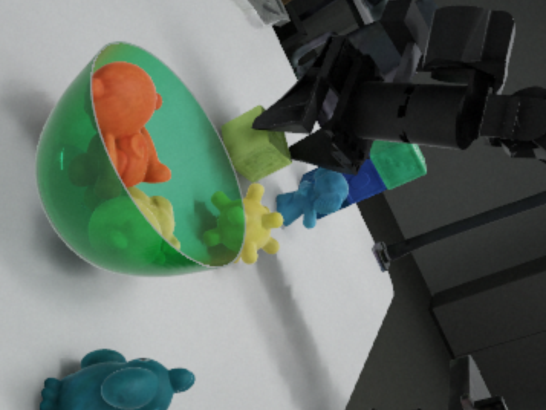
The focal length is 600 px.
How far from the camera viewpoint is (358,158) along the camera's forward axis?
0.646m

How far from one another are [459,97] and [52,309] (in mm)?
392

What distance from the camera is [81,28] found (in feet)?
1.618

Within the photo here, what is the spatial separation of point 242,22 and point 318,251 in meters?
0.391

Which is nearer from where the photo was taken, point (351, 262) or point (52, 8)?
point (52, 8)

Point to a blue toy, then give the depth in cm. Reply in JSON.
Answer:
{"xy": [308, 198], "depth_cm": 71.9}

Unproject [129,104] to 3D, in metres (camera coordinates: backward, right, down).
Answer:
(-0.362, -0.088, -0.062)

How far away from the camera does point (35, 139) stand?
1.244 feet

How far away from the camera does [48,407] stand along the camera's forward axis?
0.291 meters

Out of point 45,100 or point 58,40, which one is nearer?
point 45,100

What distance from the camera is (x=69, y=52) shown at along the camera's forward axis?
460mm

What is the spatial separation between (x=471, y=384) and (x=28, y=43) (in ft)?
2.028

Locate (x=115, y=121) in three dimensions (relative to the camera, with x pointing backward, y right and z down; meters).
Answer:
(-0.363, -0.097, -0.052)

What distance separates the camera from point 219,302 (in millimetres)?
510

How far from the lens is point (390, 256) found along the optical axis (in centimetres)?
112.4

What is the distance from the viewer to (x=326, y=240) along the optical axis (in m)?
0.862

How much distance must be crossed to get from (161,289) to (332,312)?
0.363 m

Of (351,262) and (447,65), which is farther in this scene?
(351,262)
